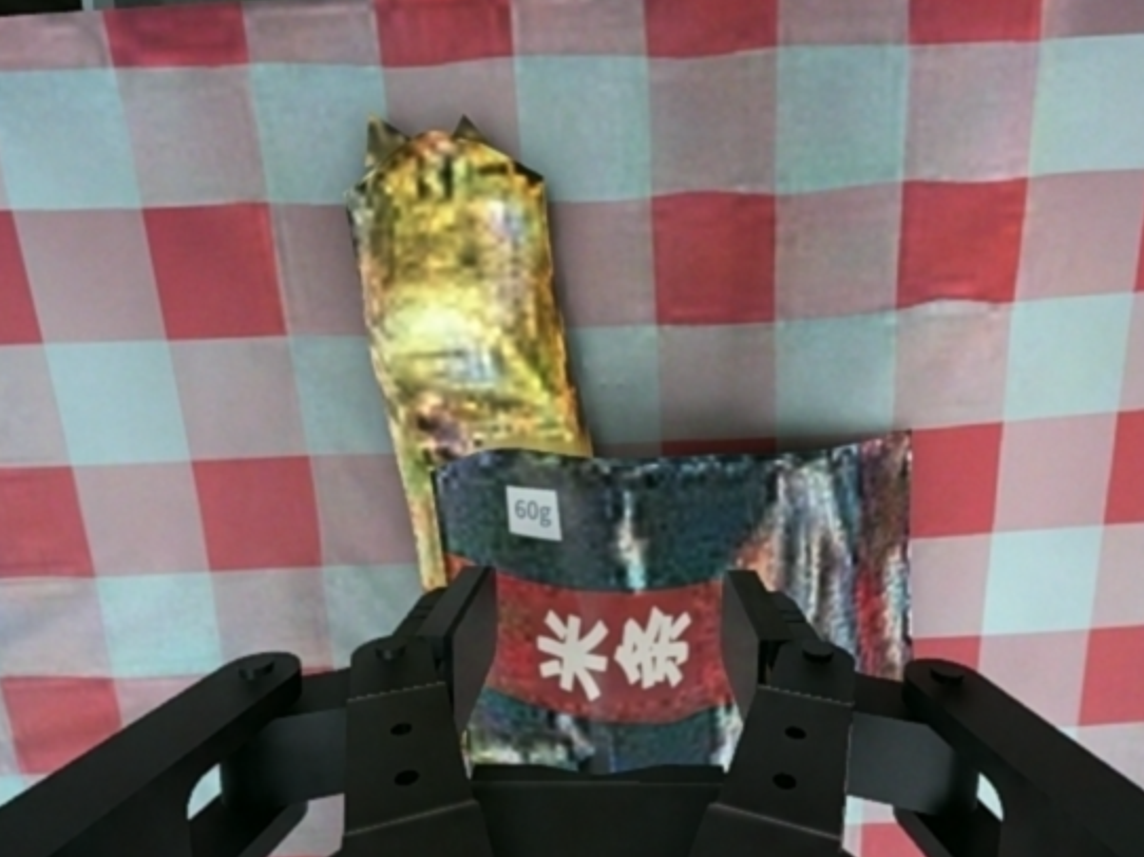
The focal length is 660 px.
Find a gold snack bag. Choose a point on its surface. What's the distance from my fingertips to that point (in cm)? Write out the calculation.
Where the fingertips would meet: at (609, 614), depth: about 14.9 cm
Gold snack bag: at (435, 239), depth: about 19.2 cm
Forward = object depth - fingertip depth = 19.2 - 14.9 = 4.3 cm
Right of the fingertips: about -5.2 cm
Down from the fingertips: about -9.6 cm
Straight-line distance = sqrt(forward^2 + right^2 + down^2) = sqrt(4.3^2 + (-5.2)^2 + (-9.6)^2) = 11.7 cm
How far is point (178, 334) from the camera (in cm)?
21.6
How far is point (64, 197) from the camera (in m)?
0.207
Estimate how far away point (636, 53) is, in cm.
20.1
